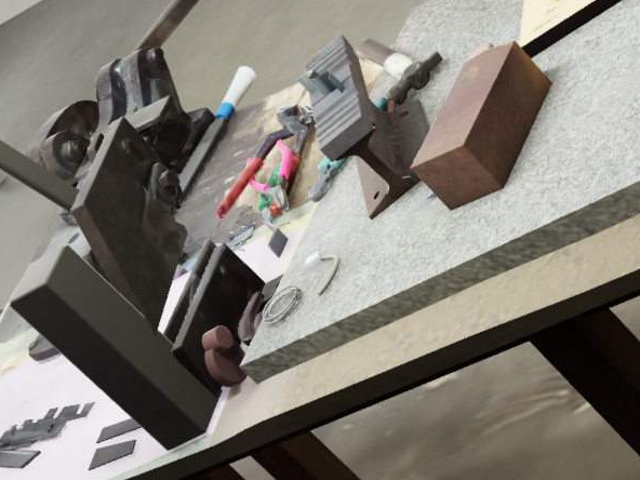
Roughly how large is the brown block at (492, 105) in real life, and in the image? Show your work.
Actual size ≈ 18.1 cm
Edges: (443, 203), (522, 49)
Size in the image = √((522 - 443)² + (203 - 49)²) = 173 px
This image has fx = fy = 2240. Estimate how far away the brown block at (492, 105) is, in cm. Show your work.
Depth = focal length × actual size / size in the image = 2240 × 18.1 / 173 = 234.4 cm
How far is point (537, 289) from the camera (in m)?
2.10
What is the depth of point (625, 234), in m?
2.08
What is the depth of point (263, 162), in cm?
271.3
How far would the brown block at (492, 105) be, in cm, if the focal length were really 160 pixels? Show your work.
Depth = focal length × actual size / size in the image = 160 × 18.1 / 173 = 16.7 cm
